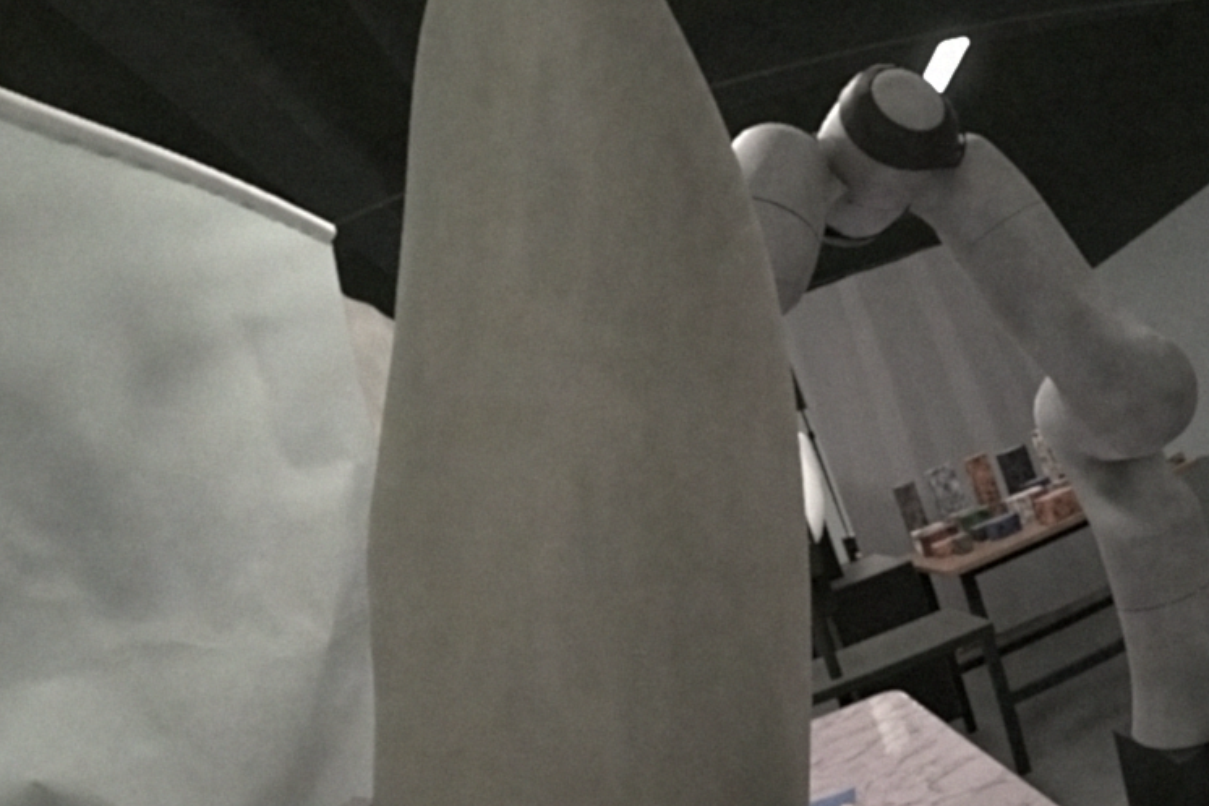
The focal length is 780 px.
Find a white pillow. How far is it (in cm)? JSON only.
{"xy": [642, 482], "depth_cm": 10.8}
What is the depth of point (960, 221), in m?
0.660
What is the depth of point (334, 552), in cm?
105.9
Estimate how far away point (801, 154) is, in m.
0.623
